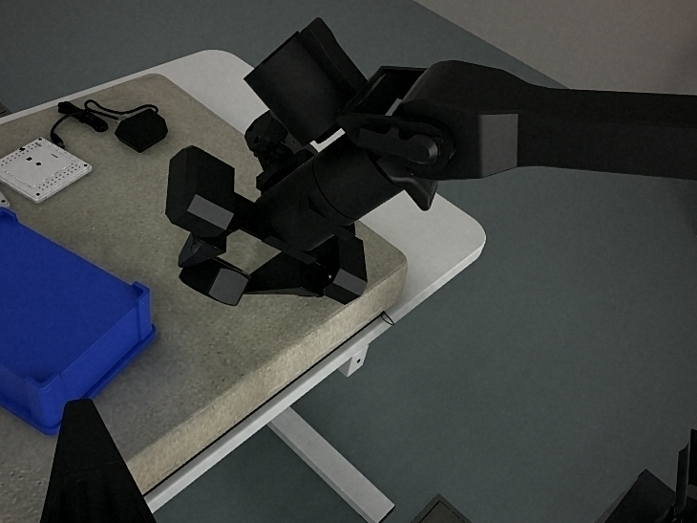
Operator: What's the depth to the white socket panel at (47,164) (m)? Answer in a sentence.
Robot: I'd estimate 0.84 meters.
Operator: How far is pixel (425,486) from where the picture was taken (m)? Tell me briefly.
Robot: About 1.46 meters.
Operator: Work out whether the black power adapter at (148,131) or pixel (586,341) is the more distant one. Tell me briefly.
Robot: Pixel (586,341), by depth.
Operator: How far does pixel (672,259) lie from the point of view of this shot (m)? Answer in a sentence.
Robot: It's about 2.13 meters away.
